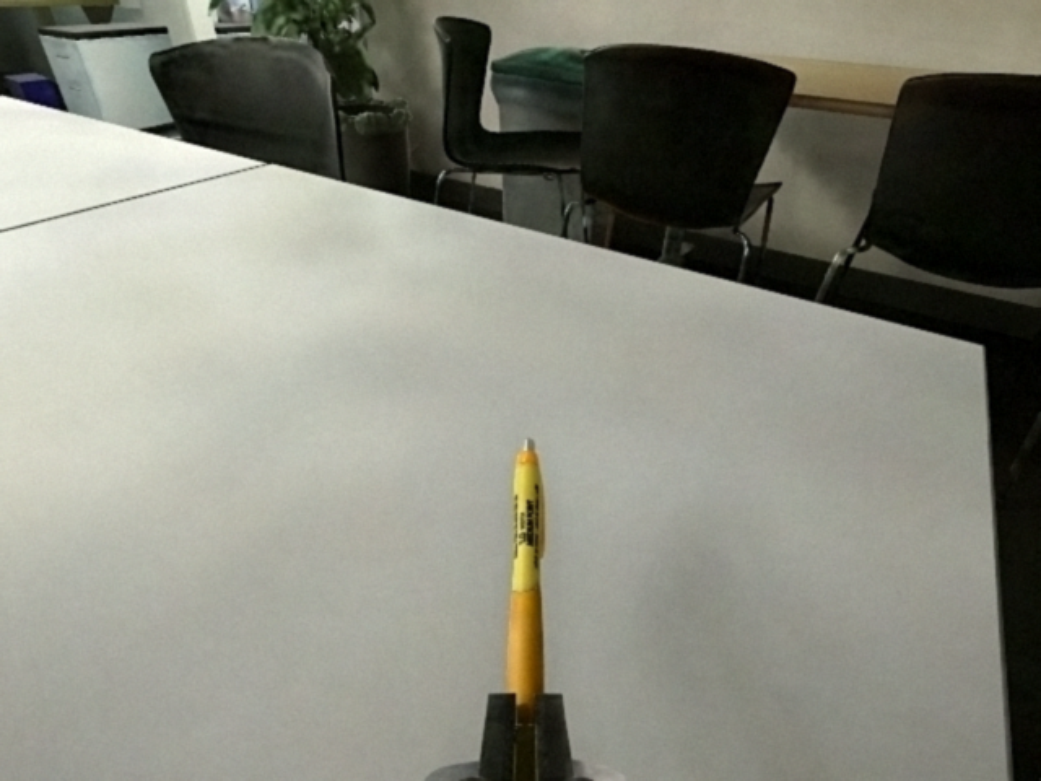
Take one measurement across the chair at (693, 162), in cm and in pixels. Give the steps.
Real span ≈ 41.4 cm
Edge pixels: (582, 147), (758, 172)
Span in the image = √((758 - 582)² + (172 - 147)²) = 178 px
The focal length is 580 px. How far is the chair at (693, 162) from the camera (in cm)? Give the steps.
Distance from the camera = focal length · real span / span in the image = 580 · 41.4 / 178 = 134.9 cm
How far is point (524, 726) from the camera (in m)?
0.148
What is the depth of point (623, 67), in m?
1.247
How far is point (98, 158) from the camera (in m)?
0.718
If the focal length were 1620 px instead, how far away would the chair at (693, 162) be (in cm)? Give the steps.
Distance from the camera = focal length · real span / span in the image = 1620 · 41.4 / 178 = 376.8 cm
